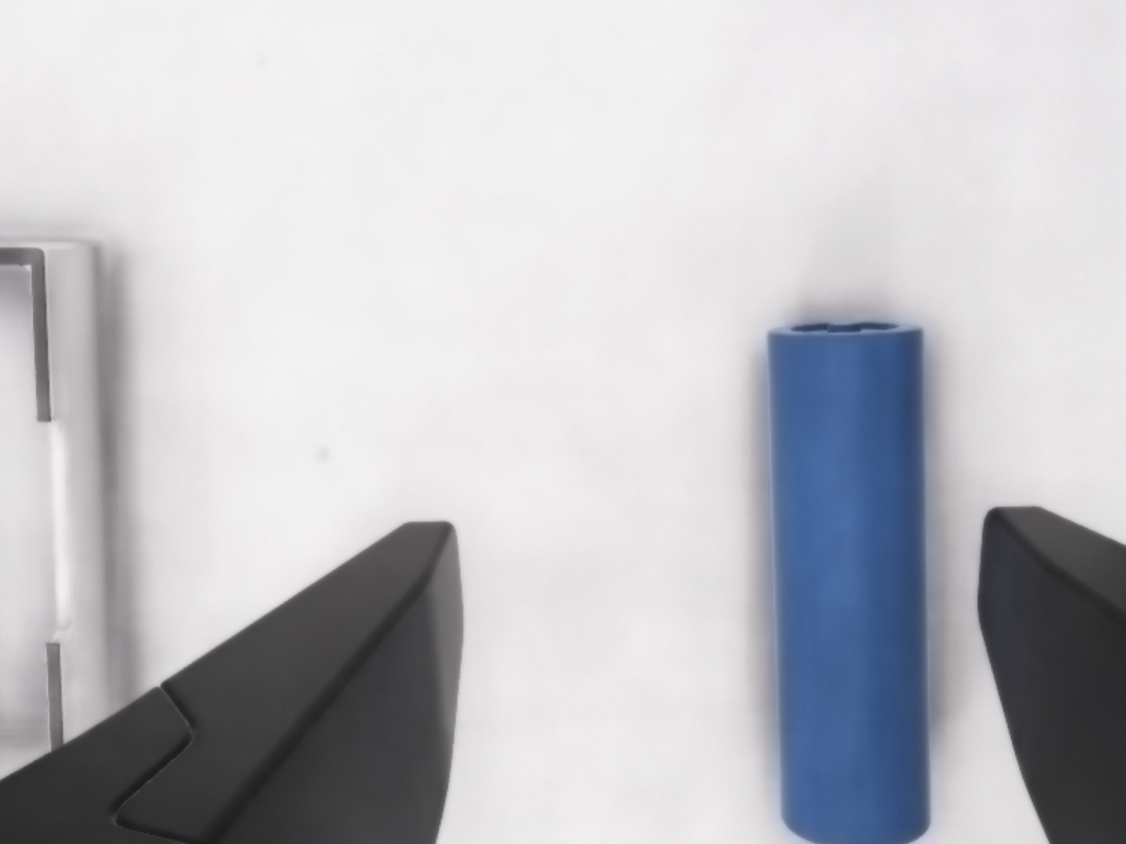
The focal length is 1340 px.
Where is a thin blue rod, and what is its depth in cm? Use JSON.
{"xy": [843, 451], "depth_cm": 12.2}
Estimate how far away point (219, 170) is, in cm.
13.5
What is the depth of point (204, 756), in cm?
6.7
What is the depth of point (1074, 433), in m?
0.14
